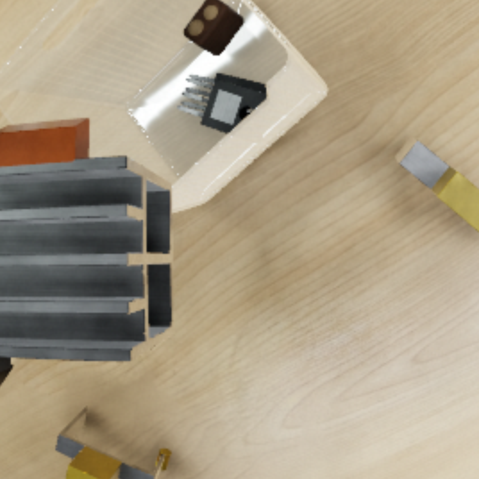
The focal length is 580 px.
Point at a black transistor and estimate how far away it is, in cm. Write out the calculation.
Position in the image: (231, 95)
Edges: (213, 128), (228, 82)
Size in the image = √((228 − 213)² + (128 − 82)²) = 48 px
Physical size ≈ 2.5 cm
Depth = focal length × physical size / size in the image = 580 × 2.5 / 48 = 30.2 cm
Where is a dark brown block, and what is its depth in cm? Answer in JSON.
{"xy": [211, 36], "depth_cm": 29.3}
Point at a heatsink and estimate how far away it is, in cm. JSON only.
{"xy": [6, 290], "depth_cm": 14.9}
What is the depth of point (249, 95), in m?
0.29
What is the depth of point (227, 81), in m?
0.31
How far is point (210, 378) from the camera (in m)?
0.35
